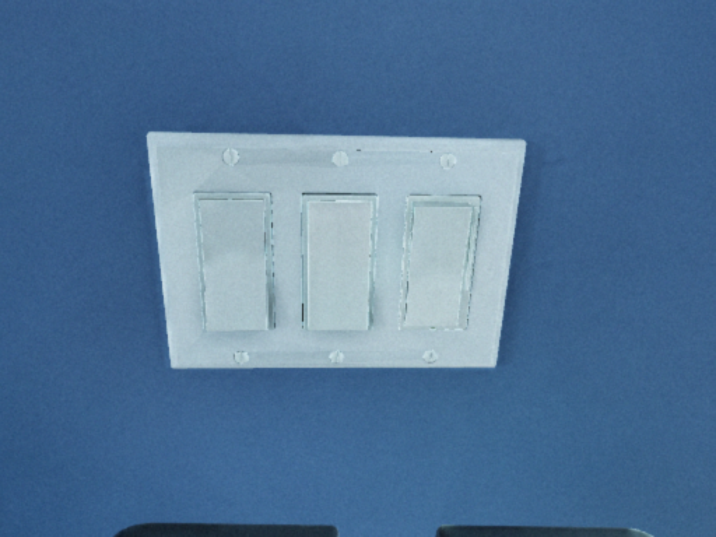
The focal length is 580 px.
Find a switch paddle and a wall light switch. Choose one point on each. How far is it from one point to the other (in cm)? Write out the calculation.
Switch paddle: at (245, 276), depth ~ 26.2 cm
Wall light switch: at (462, 164), depth ~ 25.1 cm
Offset across the image ~ 10.7 cm
Depth offset = 26.2 - 25.1 = 1.1 cm
Straight-line distance = sqrt(offset across the image**2 + depth offset**2) = sqrt(10.7**2 + 1.1**2) = 10.8 cm
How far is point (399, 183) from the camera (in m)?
0.253
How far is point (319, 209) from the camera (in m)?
0.253
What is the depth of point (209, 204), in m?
0.249
